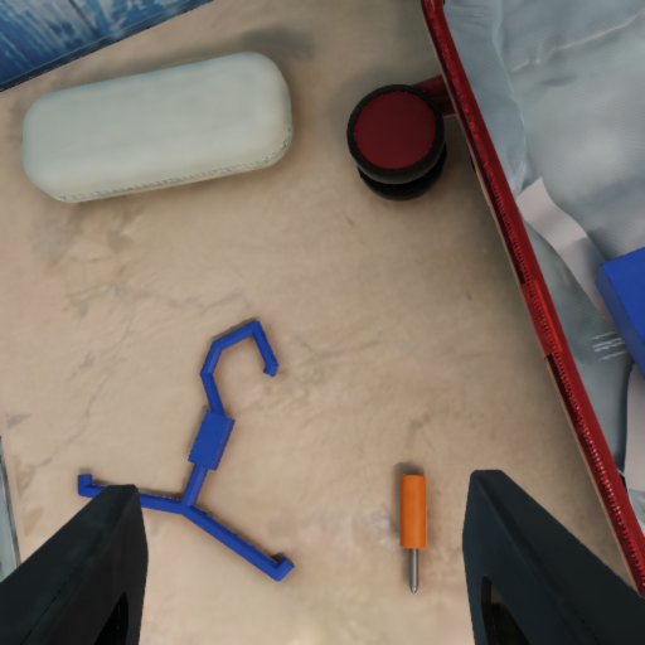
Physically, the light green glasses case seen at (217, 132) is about 175 millimeters in length.
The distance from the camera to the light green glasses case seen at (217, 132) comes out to 444 millimeters.
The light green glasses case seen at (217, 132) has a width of 73 millimeters.
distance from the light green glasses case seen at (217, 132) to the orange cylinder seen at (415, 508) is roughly 247 millimeters
